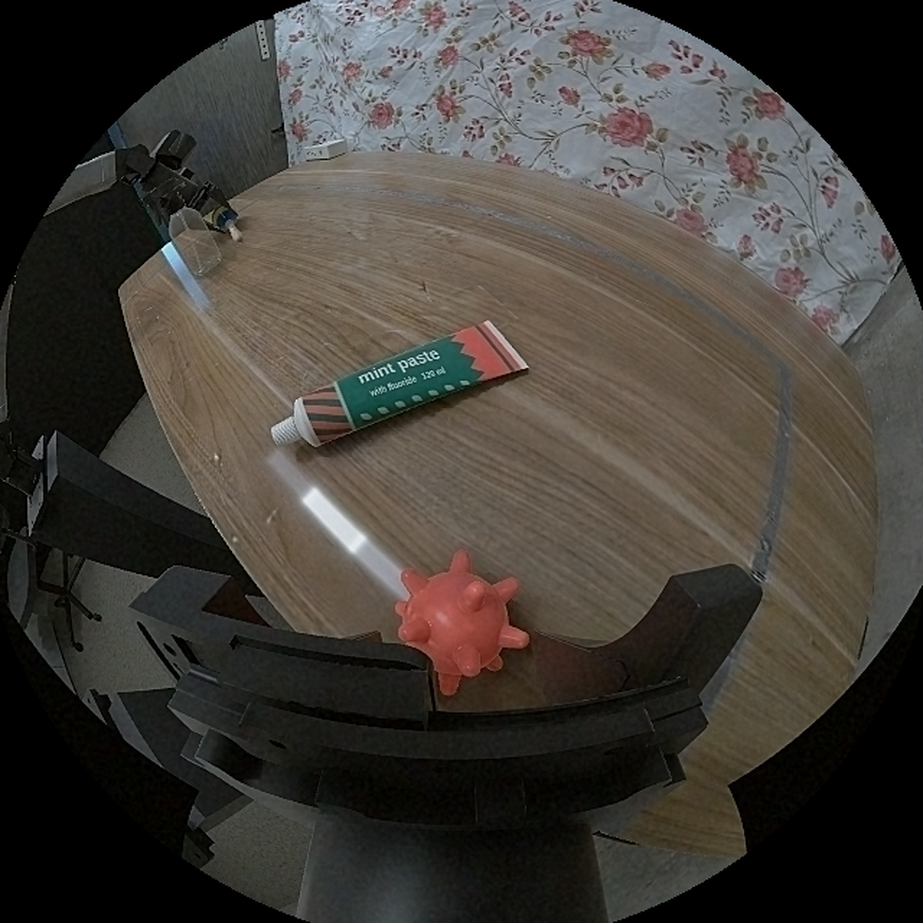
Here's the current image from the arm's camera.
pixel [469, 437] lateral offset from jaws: 0.008 m right
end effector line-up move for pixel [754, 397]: 0.294 m right, then 0.111 m up
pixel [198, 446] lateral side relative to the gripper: left
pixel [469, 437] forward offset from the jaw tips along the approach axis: 0.108 m
